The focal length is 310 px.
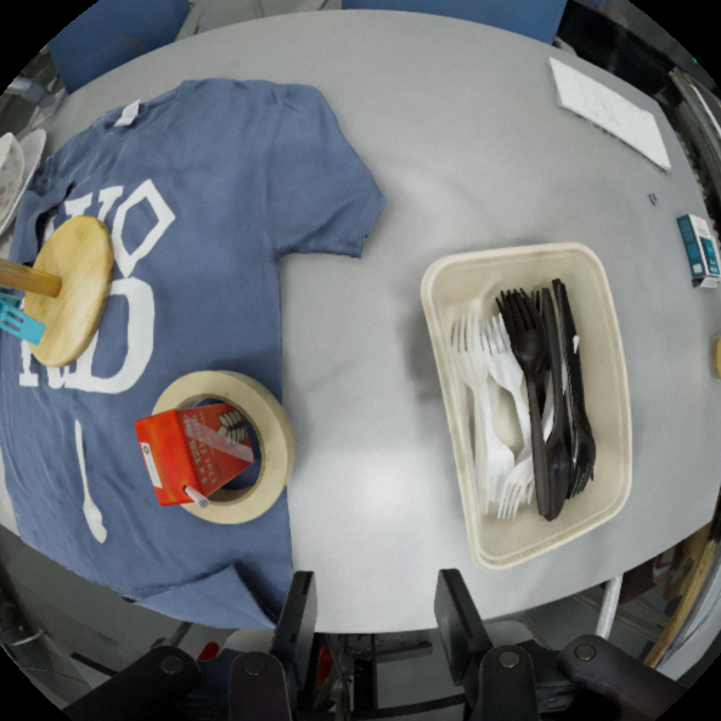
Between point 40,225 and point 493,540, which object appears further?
point 40,225

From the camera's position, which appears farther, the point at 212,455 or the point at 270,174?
the point at 270,174

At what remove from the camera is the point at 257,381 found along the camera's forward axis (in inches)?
8.66

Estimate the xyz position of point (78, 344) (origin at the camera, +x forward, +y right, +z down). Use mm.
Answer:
(209, -262, -17)

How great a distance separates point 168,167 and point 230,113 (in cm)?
8.2

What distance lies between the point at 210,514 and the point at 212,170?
0.289m

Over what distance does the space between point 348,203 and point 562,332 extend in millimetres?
186

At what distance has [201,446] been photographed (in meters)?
0.150

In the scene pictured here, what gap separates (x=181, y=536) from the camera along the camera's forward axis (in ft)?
0.707

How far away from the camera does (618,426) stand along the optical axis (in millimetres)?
183

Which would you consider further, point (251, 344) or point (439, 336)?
point (251, 344)

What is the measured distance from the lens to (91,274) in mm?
210

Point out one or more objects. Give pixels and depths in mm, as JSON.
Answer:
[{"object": "red drink carton", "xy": [202, 455], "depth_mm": 148}, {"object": "beige masking tape roll", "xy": [246, 500], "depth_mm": 193}, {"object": "wooden mug tree", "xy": [74, 280], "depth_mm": 210}, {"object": "black plastic fork", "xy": [530, 354], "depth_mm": 199}, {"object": "white napkin", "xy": [581, 96], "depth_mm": 234}, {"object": "blue clip", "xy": [32, 334], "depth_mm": 176}]

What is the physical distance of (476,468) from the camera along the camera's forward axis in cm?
21.2

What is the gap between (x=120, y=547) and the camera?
21.3 cm

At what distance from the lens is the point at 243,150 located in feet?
0.751

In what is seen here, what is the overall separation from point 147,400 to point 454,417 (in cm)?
23.8

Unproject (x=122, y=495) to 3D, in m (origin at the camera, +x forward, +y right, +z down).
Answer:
(0.215, -0.224, 0.124)
